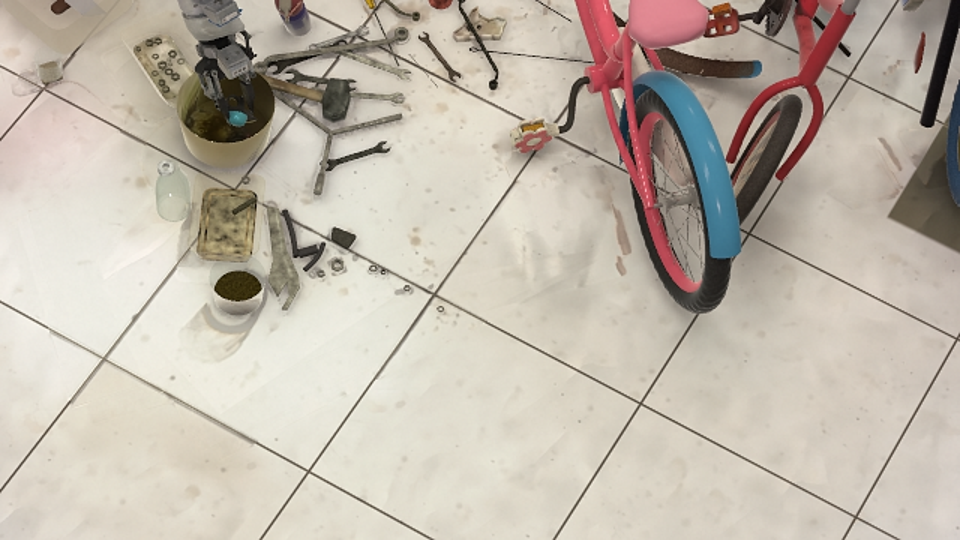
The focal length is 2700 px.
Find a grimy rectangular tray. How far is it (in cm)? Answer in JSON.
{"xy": [231, 230], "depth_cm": 445.6}
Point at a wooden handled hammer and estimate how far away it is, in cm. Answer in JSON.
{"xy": [333, 105], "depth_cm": 457.1}
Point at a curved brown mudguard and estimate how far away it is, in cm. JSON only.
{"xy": [716, 71], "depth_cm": 466.8}
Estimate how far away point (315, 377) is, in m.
4.32
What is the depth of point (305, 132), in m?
4.57
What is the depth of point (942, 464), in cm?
430.5
